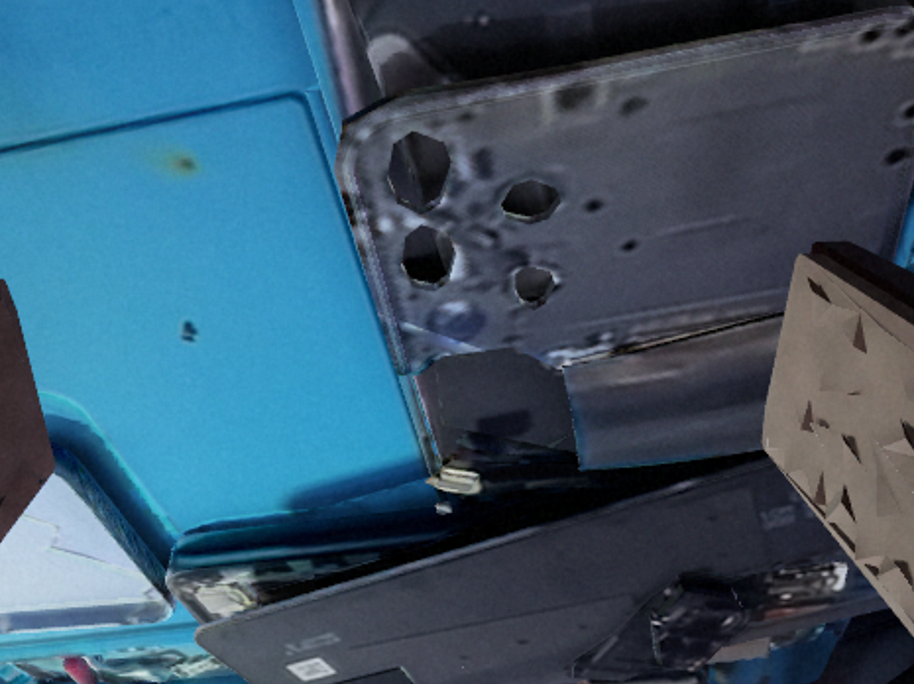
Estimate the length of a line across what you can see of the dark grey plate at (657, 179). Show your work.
Physical size ≈ 7.3 cm
Edges: (375, 305), (904, 214)
Apparent size = sqrt((904 - 375)^2 + (305 - 214)^2) = 537 px
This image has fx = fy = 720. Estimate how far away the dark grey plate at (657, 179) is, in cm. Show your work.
Depth = focal length * physical size / apparent size = 720 * 7.3 / 537 = 9.8 cm
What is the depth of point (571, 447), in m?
0.141
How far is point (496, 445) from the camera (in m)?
0.145
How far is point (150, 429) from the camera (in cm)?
15.2
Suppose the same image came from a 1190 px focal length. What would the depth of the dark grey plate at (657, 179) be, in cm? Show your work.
Depth = focal length * physical size / apparent size = 1190 * 7.3 / 537 = 16.2 cm
